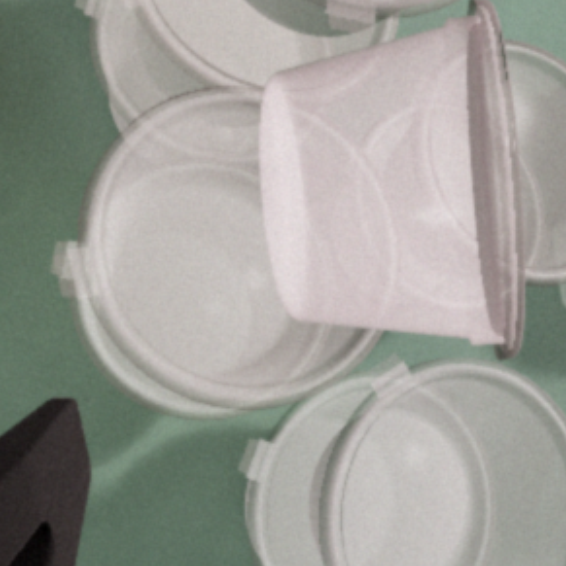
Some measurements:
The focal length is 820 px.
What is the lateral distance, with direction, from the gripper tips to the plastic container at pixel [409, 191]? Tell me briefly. Looks like 0.5 inches right.
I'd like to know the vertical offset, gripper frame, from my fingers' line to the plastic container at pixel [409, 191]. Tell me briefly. Roughly 0.5 inches up.
